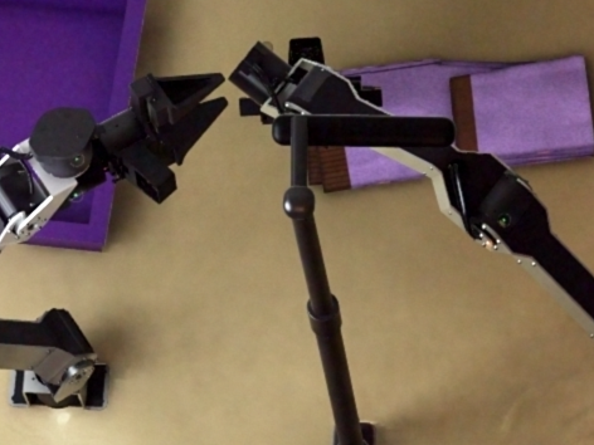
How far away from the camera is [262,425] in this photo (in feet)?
14.18

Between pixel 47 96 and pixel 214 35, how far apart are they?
21.5 cm

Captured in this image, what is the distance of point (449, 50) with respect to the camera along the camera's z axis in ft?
14.70

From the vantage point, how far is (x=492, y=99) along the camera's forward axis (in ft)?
14.55

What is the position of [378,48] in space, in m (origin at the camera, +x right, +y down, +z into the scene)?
(0.097, -0.209, 4.489)

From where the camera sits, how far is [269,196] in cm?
442.8

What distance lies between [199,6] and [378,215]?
35.2 centimetres

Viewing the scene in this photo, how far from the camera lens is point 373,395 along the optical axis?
4.33m

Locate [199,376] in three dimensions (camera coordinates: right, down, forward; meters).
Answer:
(-0.113, 0.179, 4.351)

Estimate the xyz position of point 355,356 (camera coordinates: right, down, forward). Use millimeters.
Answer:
(68, 156, 4346)

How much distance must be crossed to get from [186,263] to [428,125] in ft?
3.00

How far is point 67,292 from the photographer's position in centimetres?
440.3

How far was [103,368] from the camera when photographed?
4.36 meters

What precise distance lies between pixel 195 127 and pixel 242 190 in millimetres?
509

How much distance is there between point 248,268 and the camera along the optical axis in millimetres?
4397

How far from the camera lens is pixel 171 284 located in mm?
4396
